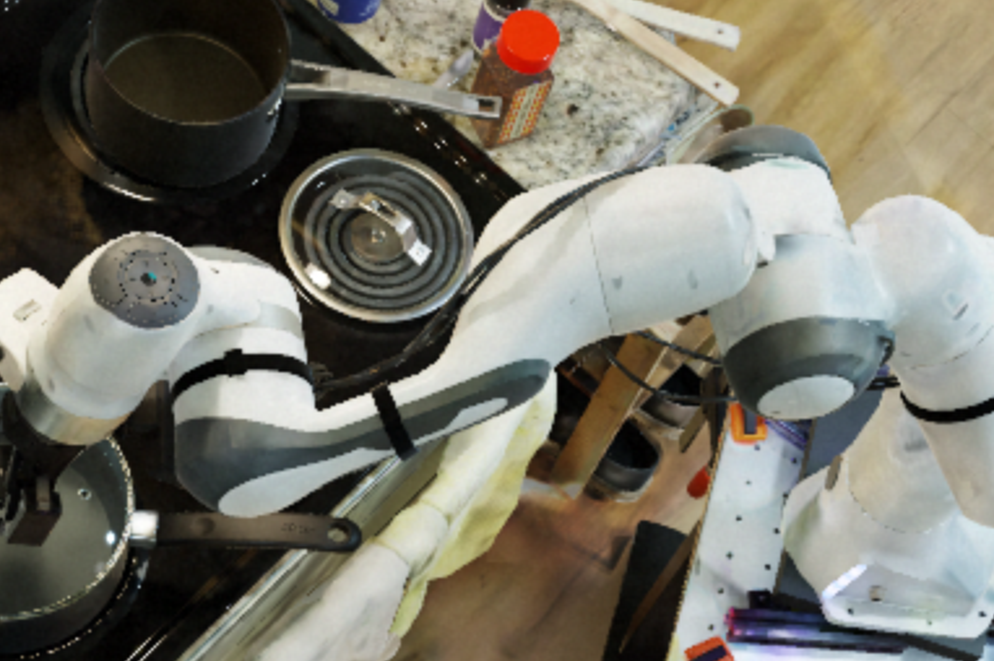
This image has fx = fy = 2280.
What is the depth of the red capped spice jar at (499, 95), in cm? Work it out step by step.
Real size ≈ 7.2 cm
Endpoints: (471, 85), (540, 112)
Size in pixels = √((540 − 471)² + (112 − 85)²) = 74 px
Depth = focal length × real size ÷ size in pixels = 2280 × 7.2 ÷ 74 = 221.8 cm
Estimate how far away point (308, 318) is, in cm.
204.5
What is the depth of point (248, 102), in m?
2.094
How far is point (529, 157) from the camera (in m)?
2.218
